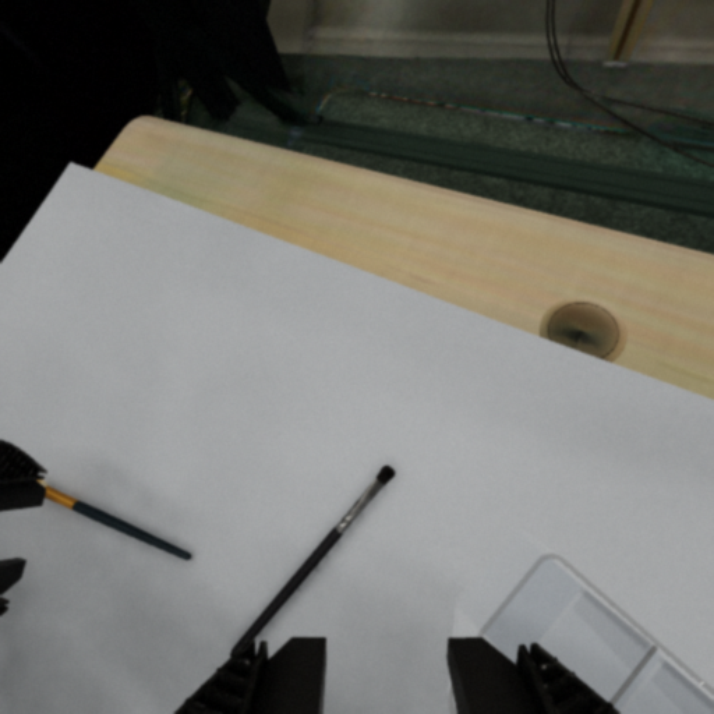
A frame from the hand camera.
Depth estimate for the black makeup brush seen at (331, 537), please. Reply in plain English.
The z-distance from the camera to the black makeup brush seen at (331, 537) is 23.3 cm.

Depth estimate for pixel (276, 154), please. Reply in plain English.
The z-distance from the camera to pixel (276, 154) is 38.1 cm.

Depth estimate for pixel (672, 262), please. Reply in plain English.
The z-distance from the camera to pixel (672, 262) is 25.6 cm.

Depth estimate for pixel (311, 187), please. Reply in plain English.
The z-distance from the camera to pixel (311, 187) is 35.7 cm.

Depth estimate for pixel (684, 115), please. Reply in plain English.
The z-distance from the camera to pixel (684, 115) is 92.8 cm.

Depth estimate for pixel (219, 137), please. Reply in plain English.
The z-distance from the camera to pixel (219, 137) is 41.0 cm.

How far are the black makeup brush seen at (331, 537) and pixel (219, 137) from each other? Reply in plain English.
The vector from the black makeup brush seen at (331, 537) to pixel (219, 137) has a length of 41.6 cm.

